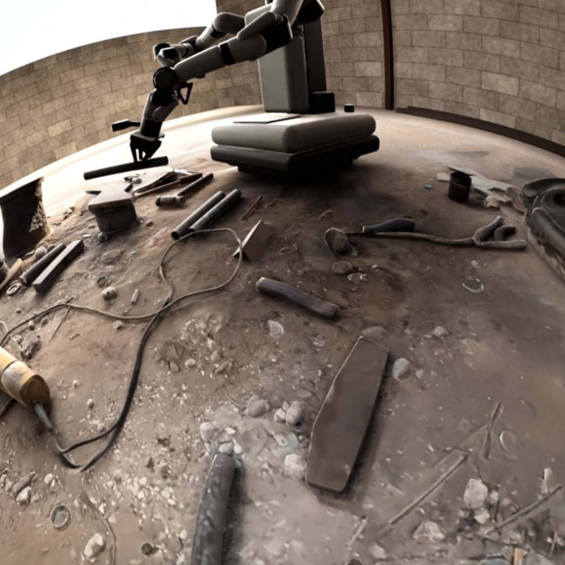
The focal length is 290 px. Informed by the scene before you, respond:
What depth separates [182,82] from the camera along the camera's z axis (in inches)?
30.05

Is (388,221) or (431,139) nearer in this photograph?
(388,221)

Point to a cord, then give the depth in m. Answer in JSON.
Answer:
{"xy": [76, 445], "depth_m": 0.268}

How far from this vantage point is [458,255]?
52.7 centimetres

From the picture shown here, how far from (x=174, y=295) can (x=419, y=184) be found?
2.648 ft

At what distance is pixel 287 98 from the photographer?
854mm

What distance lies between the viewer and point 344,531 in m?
0.212

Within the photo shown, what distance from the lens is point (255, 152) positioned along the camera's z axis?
34.38 inches

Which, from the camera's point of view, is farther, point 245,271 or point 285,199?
point 285,199

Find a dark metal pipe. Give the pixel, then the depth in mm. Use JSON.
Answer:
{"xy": [119, 168], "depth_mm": 685}

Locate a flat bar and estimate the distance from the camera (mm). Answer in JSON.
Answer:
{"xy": [364, 364], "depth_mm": 364}

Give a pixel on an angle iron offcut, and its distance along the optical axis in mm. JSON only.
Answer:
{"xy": [262, 232], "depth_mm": 663}

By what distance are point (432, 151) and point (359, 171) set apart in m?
0.638

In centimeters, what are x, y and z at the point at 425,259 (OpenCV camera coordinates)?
(28.5, -4.7, 53.6)

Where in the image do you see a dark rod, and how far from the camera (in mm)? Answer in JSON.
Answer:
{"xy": [278, 288], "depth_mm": 489}

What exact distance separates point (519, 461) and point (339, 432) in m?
0.237

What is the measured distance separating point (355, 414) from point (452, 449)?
5.05 inches

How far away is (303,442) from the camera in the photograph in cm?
30.2

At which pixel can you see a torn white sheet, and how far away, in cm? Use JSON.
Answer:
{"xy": [477, 179], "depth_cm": 88.4}

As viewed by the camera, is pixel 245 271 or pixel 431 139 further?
pixel 431 139

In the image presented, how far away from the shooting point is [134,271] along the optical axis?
617 millimetres

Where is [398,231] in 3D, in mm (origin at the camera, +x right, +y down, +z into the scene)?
(253, -112, 602)

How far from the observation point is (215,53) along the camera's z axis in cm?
51.6
